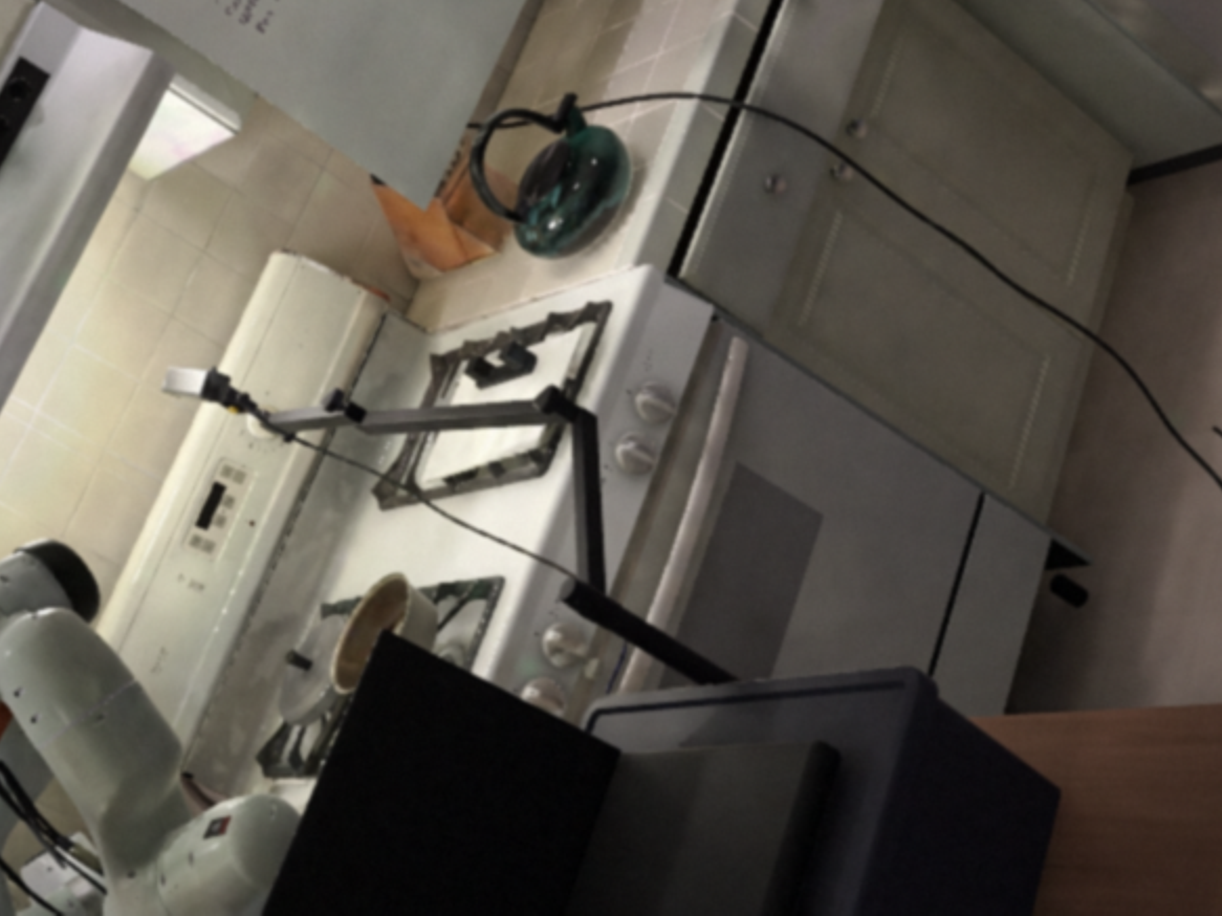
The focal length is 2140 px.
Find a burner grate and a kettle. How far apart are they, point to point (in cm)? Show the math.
Burner grate: at (558, 323), depth ≈ 288.0 cm
Kettle: at (585, 185), depth ≈ 288.2 cm
Offset across the image ≈ 19.0 cm
Depth offset = 288.2 - 288.0 = 0.2 cm
Total distance = √(offset across the image² + depth offset²) = √(19.0² + 0.2²) = 19.0 cm
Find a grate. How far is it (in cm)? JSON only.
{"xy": [437, 365], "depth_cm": 311.5}
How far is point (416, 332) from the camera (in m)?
3.214
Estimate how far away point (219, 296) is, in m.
3.135
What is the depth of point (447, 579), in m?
2.768
